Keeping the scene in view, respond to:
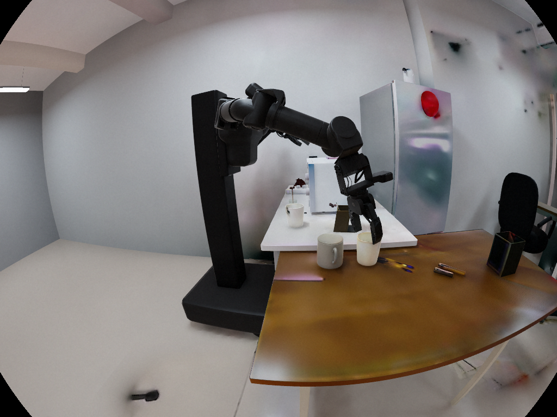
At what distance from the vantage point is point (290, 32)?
1.563 m

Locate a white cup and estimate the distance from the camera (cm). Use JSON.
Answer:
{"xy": [293, 220], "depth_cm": 94.3}

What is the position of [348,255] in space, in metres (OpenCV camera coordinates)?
(0.247, 0.165, 0.744)

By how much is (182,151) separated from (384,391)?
95.44 inches

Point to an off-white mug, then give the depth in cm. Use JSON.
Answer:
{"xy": [334, 256], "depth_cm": 65.4}

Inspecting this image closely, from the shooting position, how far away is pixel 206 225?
4.069 ft

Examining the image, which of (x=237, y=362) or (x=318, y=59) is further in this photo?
(x=318, y=59)

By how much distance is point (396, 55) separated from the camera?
1.483 metres

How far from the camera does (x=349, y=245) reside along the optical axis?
0.764m

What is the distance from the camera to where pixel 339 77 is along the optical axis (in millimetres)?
1637

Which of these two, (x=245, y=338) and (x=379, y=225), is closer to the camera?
(x=379, y=225)

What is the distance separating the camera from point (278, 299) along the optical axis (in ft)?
1.797

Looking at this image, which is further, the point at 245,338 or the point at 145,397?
the point at 245,338

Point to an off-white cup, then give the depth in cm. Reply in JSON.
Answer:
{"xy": [364, 244], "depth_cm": 63.8}

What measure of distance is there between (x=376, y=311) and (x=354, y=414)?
0.718m

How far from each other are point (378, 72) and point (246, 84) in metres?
1.189

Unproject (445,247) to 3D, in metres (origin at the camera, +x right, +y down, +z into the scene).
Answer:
(0.651, 0.154, 0.688)

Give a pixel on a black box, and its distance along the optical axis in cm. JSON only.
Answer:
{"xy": [501, 265], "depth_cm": 43.7}

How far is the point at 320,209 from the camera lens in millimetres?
1106

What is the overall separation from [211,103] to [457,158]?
1.901m

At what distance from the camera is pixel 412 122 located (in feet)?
3.561
